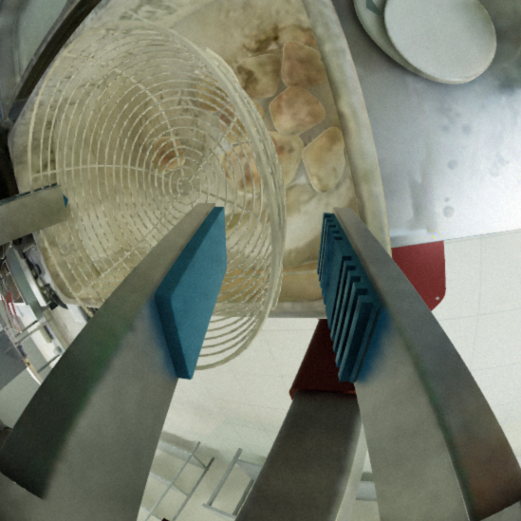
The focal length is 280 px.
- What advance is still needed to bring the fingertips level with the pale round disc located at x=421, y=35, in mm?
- 160 millimeters
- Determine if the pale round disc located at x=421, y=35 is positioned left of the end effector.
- no
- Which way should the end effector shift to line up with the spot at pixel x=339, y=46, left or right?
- right
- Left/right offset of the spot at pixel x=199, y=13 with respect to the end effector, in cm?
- left by 8.2 centimeters
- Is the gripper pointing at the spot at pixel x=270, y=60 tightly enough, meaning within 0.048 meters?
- no
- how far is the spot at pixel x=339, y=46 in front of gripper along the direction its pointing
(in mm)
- 76 millimeters
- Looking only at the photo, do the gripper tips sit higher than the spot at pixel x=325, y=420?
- yes
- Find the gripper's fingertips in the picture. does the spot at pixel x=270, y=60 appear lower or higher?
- higher
